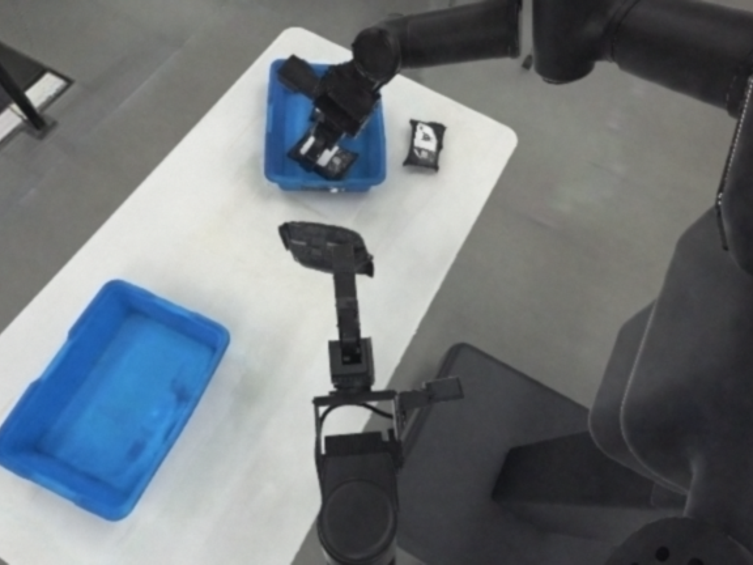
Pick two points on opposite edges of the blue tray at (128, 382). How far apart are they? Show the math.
Physical size ~ 24.3 cm
Opposite edges: (52, 358), (178, 438)
Size in pixels = sqrt((178 - 52)**2 + (438 - 358)**2) = 149 px
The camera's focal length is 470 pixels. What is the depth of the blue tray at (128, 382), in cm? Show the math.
Distance from the camera = focal length * physical size / size in pixels = 470 * 24.3 / 149 = 76.7 cm
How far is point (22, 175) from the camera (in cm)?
181.2
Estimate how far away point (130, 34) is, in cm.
213.9
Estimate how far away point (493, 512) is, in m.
1.199
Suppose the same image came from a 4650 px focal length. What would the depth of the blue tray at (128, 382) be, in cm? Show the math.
Distance from the camera = focal length * physical size / size in pixels = 4650 * 24.3 / 149 = 758.4 cm
